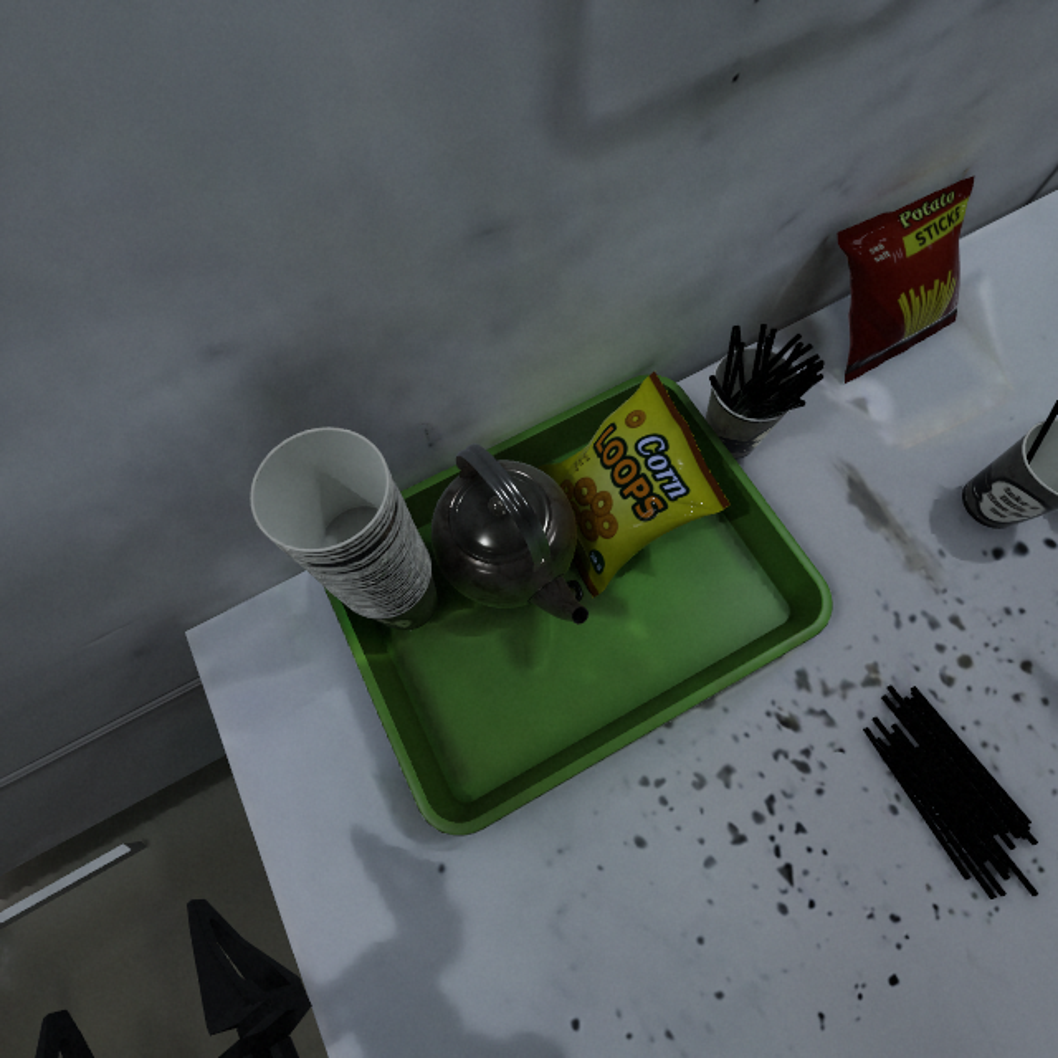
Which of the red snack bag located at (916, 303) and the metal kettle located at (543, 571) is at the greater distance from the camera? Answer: the red snack bag
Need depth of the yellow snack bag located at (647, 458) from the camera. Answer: 0.500 meters
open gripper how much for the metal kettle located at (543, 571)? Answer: 0.117 meters
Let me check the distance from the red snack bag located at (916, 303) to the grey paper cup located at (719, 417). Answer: 0.221 meters
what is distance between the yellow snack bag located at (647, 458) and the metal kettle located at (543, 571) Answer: 0.123 meters
